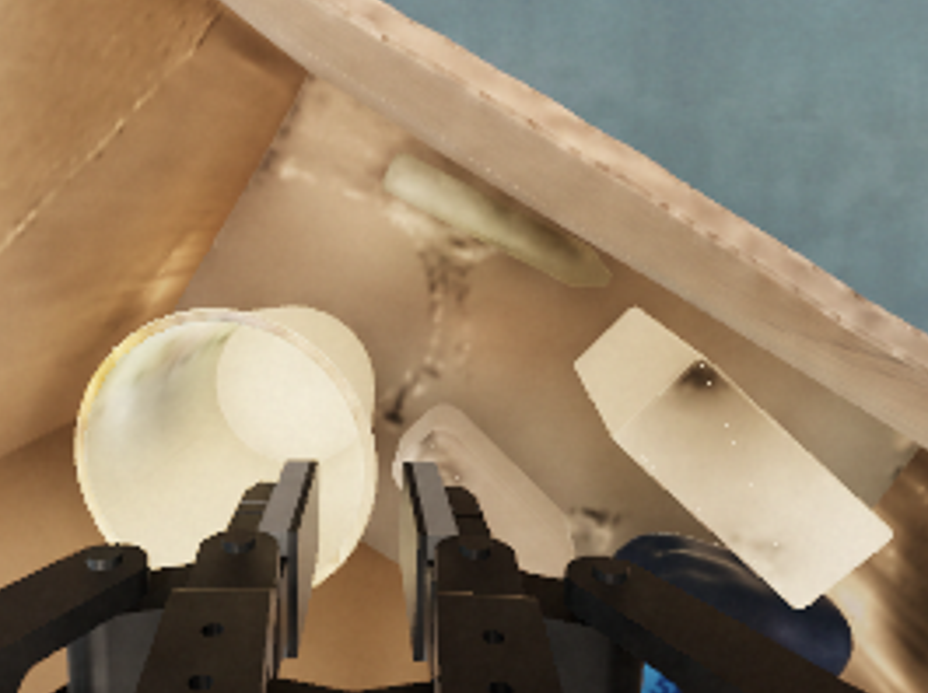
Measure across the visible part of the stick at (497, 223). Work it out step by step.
Real size ≈ 7.2 cm
Edges: (389, 168), (608, 280)
Apparent size = sqrt((608 - 389)^2 + (280 - 168)^2) = 246 px
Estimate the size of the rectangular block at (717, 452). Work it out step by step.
Real size ≈ 8.4 cm
Edges: (595, 339), (847, 573)
Apparent size = sqrt((847 - 595)^2 + (573 - 339)^2) = 344 px
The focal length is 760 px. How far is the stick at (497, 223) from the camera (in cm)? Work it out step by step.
Distance = focal length * real size / apparent size = 760 * 7.2 / 246 = 22.2 cm
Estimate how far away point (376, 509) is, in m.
0.253
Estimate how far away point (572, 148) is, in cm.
8.2
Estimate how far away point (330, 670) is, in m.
0.189
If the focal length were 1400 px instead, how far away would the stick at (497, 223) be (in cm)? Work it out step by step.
Distance = focal length * real size / apparent size = 1400 * 7.2 / 246 = 41.0 cm
